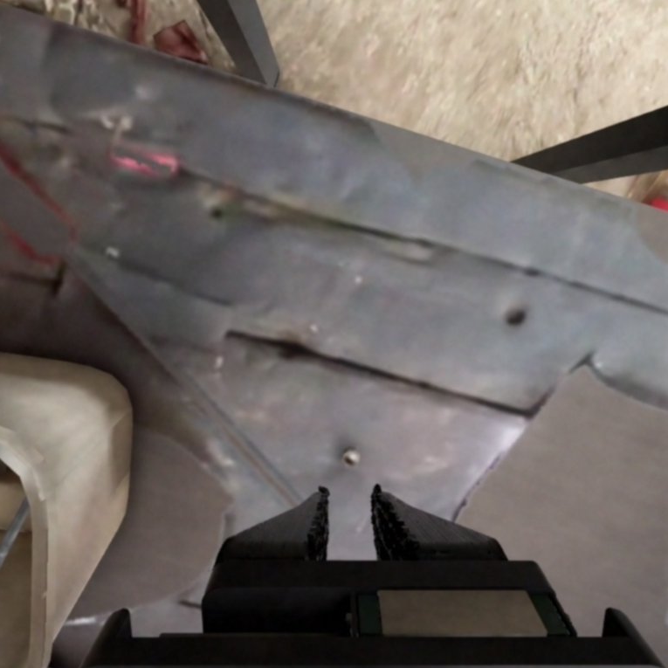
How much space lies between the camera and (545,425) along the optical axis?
0.740 feet

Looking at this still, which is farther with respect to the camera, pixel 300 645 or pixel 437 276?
pixel 437 276

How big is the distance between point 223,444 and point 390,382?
0.081 m

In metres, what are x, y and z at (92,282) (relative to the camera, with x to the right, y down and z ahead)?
(-0.103, -0.022, 0.211)

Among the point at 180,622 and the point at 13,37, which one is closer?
the point at 13,37

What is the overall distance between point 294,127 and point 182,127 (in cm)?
4.5

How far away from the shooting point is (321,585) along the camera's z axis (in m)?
0.098

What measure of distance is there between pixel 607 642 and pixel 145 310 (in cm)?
19.2

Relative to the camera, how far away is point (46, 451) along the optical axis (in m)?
0.153

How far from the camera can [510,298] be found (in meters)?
0.213

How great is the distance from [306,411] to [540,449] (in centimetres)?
10.9

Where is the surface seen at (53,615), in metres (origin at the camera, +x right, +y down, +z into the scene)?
(-0.089, 0.089, 0.156)

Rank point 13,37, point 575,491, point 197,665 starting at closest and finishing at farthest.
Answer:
1. point 197,665
2. point 13,37
3. point 575,491

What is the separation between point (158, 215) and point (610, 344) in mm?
202

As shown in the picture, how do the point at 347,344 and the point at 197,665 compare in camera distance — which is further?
the point at 347,344

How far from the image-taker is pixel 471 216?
0.206m

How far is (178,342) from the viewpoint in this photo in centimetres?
21.7

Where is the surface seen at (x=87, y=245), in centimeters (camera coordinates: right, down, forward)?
(-10.3, -3.7, 20.8)

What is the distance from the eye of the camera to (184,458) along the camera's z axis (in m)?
0.229

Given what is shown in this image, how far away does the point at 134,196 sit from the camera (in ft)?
0.668

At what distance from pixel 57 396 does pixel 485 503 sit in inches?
7.44

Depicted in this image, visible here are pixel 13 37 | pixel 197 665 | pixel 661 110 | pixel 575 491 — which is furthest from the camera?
pixel 661 110

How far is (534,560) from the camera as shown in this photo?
0.788 ft
